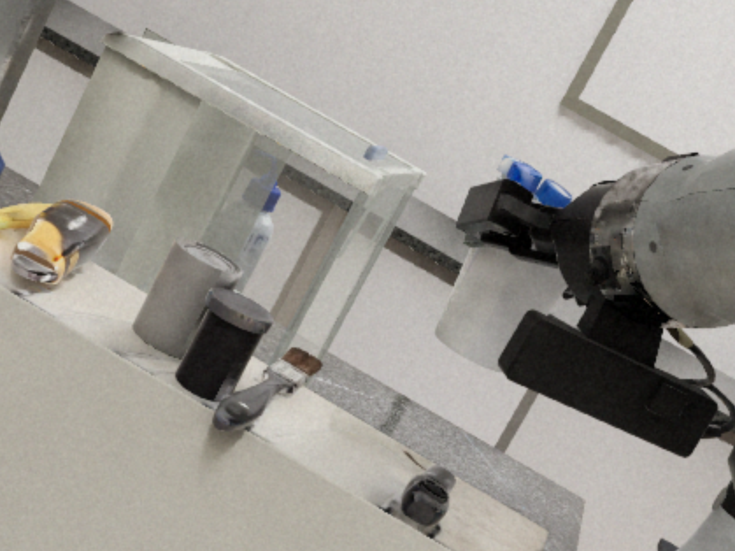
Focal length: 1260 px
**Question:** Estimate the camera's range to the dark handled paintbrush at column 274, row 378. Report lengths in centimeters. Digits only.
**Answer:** 75.0

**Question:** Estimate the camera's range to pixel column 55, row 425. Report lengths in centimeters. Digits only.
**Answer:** 69.4

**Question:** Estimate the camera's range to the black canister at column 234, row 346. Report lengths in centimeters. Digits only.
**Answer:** 67.5

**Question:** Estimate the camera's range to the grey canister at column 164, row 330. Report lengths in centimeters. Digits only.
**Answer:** 71.4

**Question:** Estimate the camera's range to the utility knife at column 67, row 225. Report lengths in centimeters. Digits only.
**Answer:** 77.7

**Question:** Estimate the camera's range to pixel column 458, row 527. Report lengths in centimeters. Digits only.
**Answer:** 69.1

